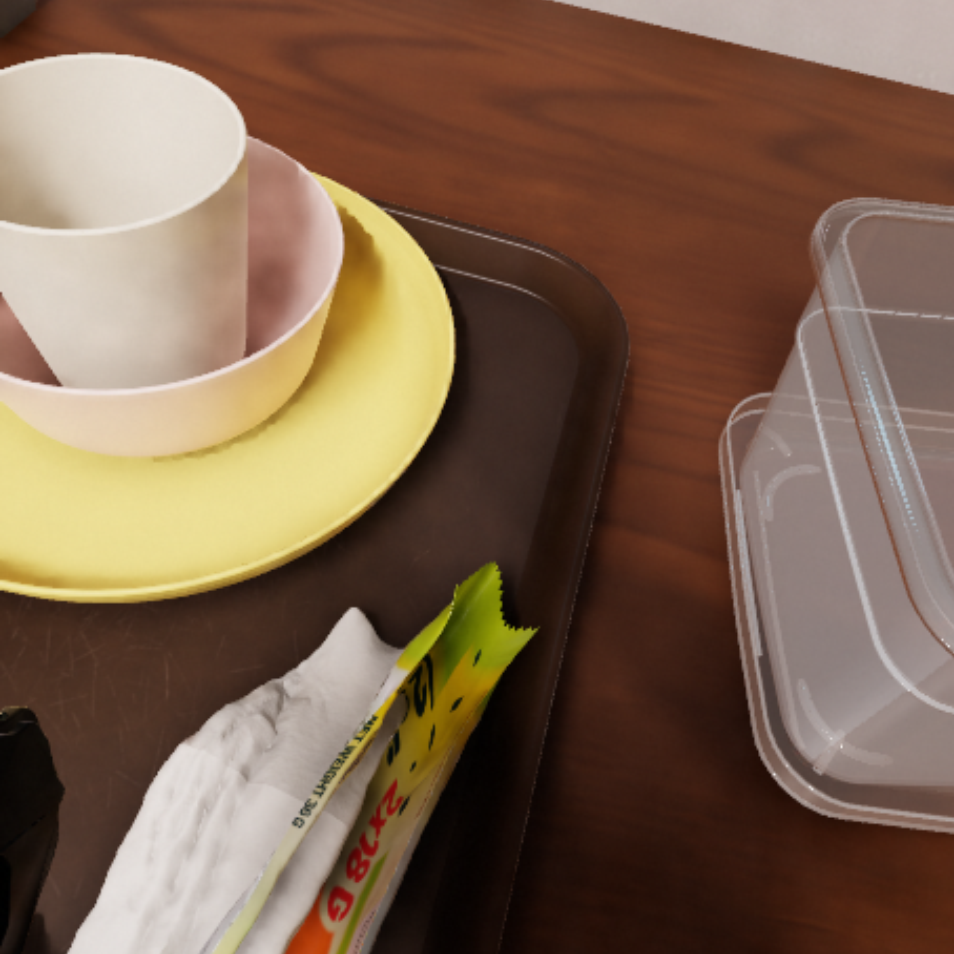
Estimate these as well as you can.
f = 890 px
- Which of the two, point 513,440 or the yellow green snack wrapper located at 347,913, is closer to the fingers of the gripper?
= yellow green snack wrapper
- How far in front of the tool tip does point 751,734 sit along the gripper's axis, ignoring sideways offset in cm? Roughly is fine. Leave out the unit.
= 12
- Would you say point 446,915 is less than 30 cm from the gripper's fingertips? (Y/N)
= Y
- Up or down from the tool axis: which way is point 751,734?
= down
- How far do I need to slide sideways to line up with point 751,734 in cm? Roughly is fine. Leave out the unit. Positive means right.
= 6
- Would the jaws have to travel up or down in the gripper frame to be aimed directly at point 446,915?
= down
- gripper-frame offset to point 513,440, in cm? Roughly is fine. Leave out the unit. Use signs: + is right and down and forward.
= [-1, 7, 20]
